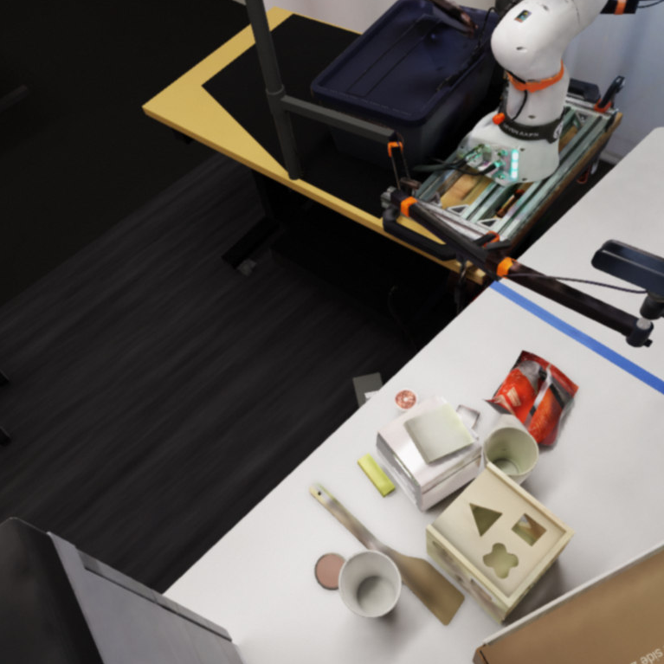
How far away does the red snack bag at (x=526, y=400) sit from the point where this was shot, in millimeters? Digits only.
1031

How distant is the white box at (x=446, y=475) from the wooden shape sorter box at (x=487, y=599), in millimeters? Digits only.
177

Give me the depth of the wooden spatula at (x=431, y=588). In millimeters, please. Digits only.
949

